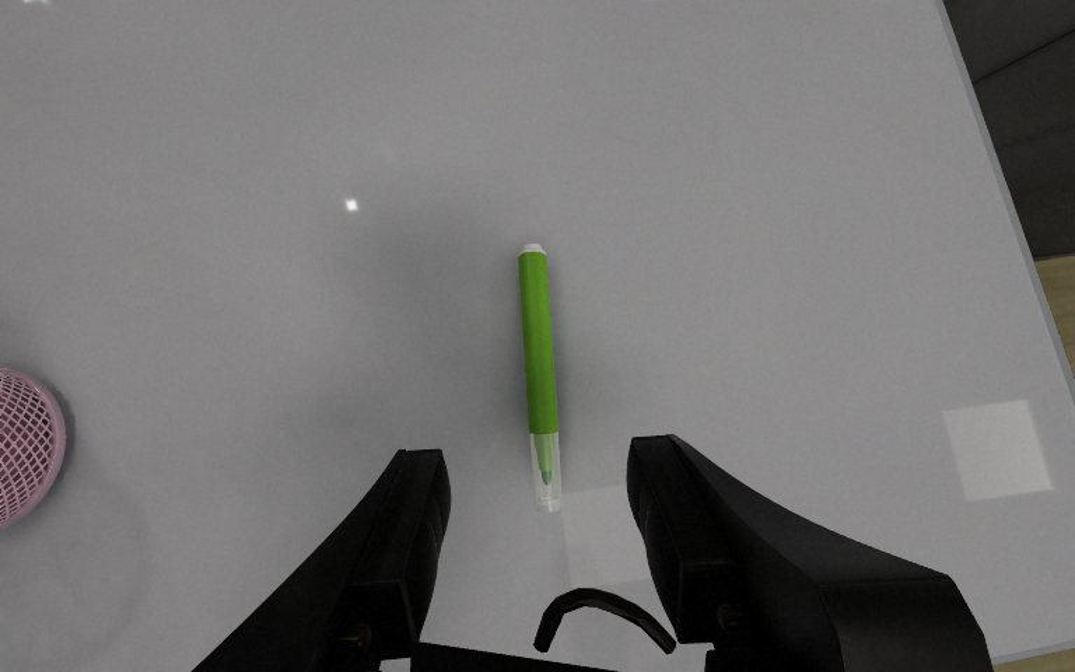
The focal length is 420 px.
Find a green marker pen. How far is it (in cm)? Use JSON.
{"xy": [546, 409], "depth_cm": 19.7}
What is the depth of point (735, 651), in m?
0.058
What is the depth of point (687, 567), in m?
0.073
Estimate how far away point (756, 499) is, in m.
0.077
